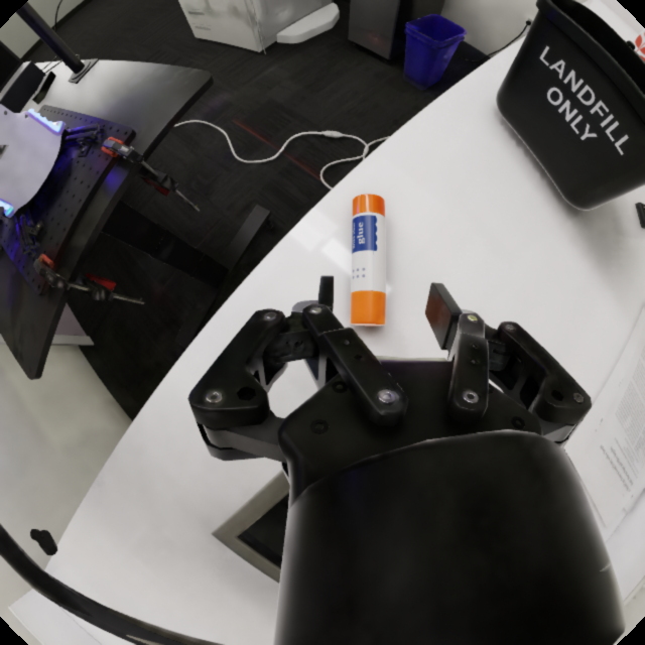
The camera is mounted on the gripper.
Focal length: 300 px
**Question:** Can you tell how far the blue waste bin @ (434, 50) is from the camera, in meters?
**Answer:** 0.843 m

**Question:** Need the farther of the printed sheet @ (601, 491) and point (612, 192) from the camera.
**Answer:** the printed sheet @ (601, 491)

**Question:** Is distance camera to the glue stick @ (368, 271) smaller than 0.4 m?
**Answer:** yep

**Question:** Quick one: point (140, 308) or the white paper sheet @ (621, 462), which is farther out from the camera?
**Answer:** point (140, 308)

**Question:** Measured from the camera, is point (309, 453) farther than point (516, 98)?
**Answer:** nope

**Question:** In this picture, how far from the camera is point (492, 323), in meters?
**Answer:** 0.237 m

